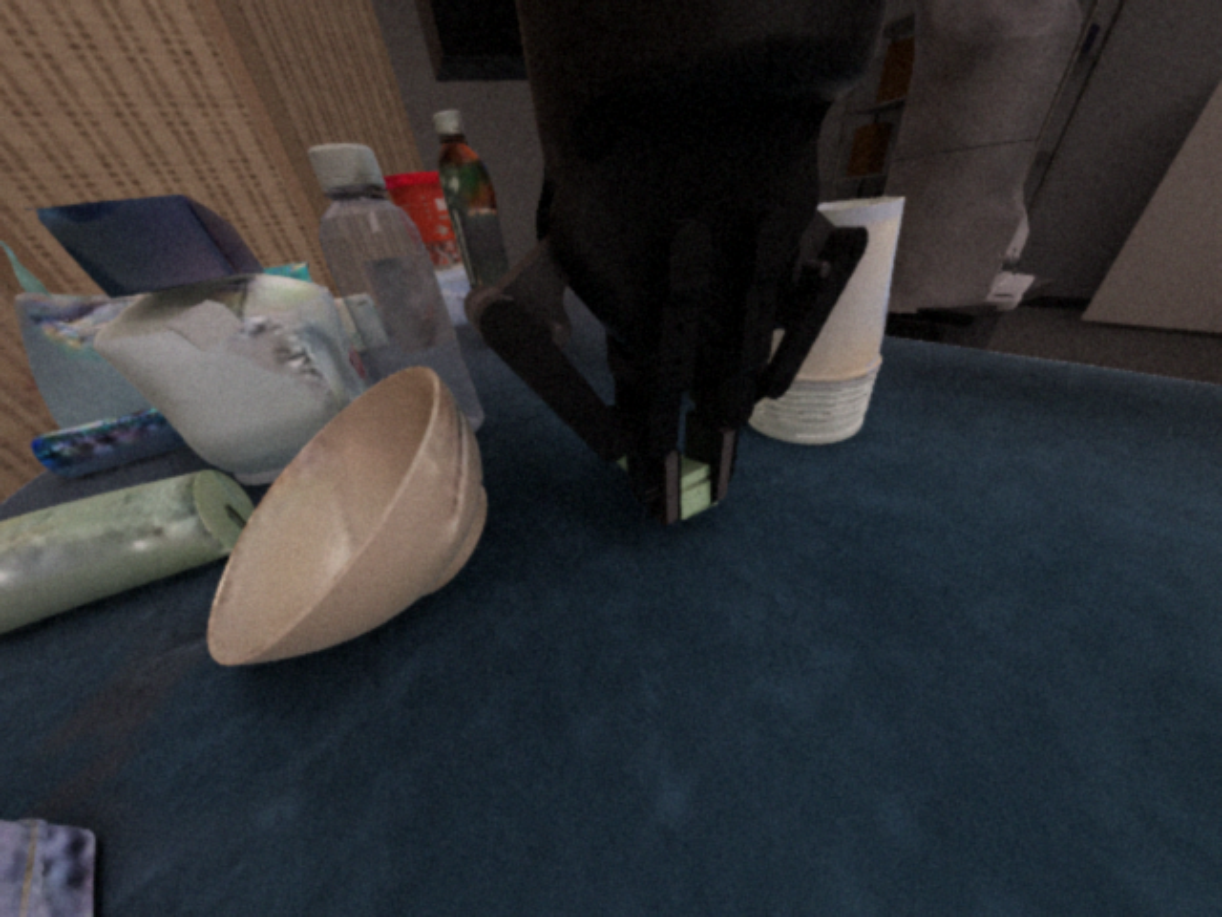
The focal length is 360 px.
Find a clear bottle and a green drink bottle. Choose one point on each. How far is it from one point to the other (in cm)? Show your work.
Clear bottle: at (379, 264), depth: about 20.0 cm
Green drink bottle: at (466, 186), depth: about 38.8 cm
Offset across the image: about 18.6 cm
Depth offset = 38.8 - 20.0 = 18.8 cm
Straight-line distance = sqrt(offset across the image^2 + depth offset^2) = sqrt(18.6^2 + 18.8^2) = 26.4 cm
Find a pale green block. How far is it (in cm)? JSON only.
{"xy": [699, 484], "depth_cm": 15.2}
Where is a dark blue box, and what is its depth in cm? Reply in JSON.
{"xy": [157, 262], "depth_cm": 17.2}
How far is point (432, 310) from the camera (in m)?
0.230
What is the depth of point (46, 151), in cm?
65.8
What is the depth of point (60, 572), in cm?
15.5
